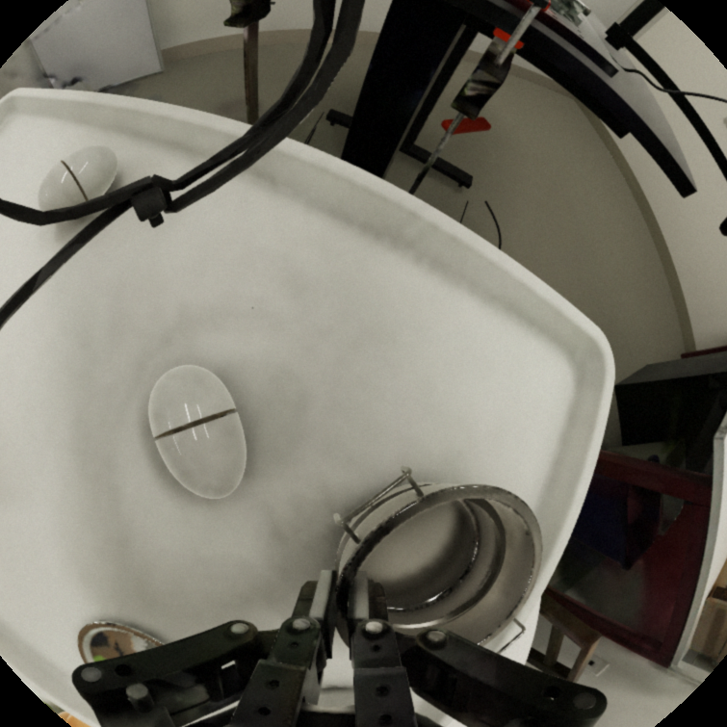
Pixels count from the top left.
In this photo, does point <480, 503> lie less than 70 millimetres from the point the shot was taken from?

no

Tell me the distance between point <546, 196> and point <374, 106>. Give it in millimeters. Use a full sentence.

From point <546, 196> to point <374, 106> it is 1385 millimetres.

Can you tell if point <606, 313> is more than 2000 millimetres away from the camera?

no

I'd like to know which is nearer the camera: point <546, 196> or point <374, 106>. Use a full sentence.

Of point <546, 196> and point <374, 106>, the one in front from the camera's view is point <374, 106>.

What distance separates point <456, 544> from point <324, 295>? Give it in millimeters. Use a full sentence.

The vector from point <456, 544> to point <324, 295> has a length of 156 millimetres.

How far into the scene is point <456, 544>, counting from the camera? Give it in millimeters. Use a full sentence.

Point <456, 544> lies at roughly 155 millimetres from the camera.

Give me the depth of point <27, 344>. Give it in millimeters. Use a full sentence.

Point <27, 344> is at a depth of 120 millimetres.

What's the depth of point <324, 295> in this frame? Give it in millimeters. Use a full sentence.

The distance from the camera to point <324, 295> is 166 millimetres.

